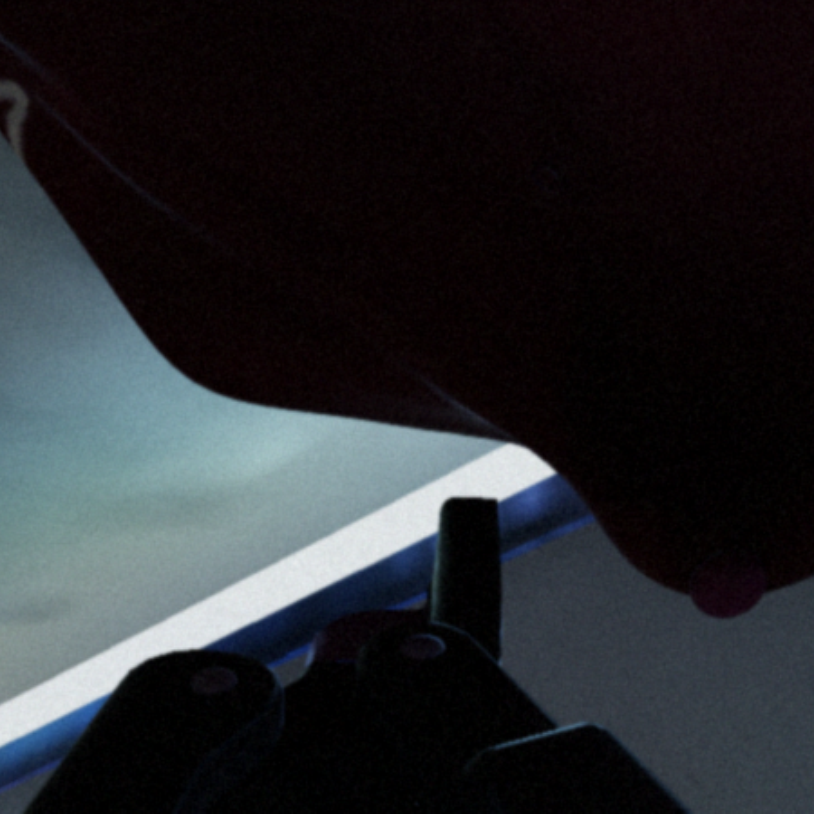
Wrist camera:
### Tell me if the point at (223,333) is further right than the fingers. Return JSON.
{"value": false}

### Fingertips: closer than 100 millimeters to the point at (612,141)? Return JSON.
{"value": true}

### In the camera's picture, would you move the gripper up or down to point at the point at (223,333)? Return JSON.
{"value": "up"}

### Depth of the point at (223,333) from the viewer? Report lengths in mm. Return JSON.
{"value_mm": 224}

